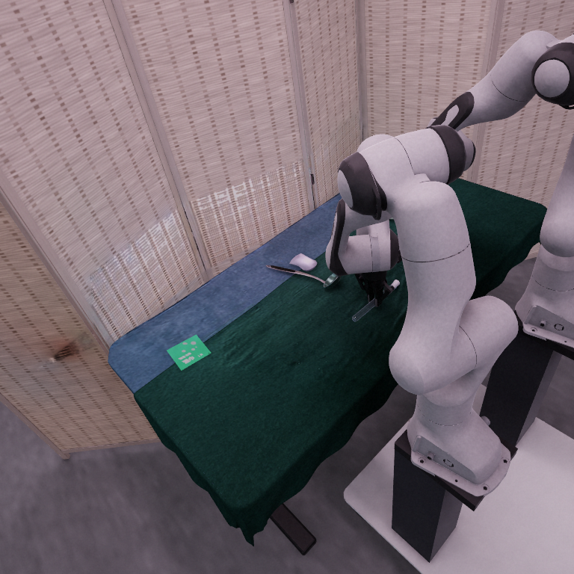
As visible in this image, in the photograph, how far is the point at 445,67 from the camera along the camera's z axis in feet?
5.765

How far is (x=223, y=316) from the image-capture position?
4.821ft

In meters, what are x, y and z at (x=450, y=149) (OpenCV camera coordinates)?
(0.263, -0.222, 0.735)

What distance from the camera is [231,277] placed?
1.604 meters

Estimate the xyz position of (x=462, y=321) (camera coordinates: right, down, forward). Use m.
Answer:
(0.306, 0.059, 0.797)

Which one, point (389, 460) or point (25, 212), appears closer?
point (25, 212)

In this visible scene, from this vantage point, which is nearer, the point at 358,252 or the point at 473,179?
the point at 358,252

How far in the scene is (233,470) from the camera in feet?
3.563

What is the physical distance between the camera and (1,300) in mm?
1327

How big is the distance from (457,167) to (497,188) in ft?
4.936

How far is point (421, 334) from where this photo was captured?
2.507ft

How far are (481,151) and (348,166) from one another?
142.7 cm

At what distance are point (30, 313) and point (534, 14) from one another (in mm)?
1953

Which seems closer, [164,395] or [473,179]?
[164,395]

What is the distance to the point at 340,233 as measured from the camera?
103.1cm

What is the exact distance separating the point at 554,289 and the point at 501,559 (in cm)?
83.2

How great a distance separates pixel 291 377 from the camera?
1.259m
